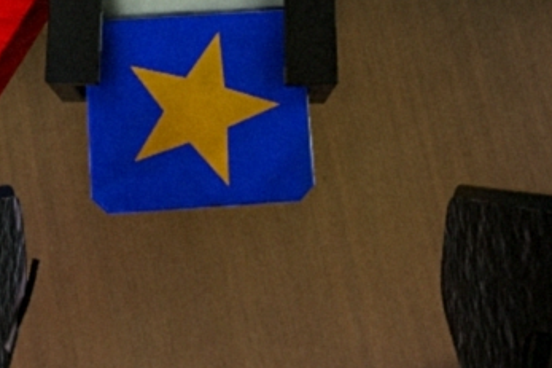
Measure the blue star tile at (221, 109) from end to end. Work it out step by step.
Actual span ~ 3.4 cm
Opposite edges: (87, 118), (308, 104)
Apparent span = sqrt((308 - 87)**2 + (118 - 104)**2) = 221 px
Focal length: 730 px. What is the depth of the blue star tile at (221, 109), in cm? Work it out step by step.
Distance from the camera = focal length * actual span / apparent span = 730 * 3.4 / 221 = 11.2 cm
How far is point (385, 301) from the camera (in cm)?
22.6
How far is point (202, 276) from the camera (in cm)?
22.7
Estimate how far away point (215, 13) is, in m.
0.116
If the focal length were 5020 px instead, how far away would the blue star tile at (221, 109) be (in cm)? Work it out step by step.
Distance from the camera = focal length * actual span / apparent span = 5020 * 3.4 / 221 = 77.2 cm
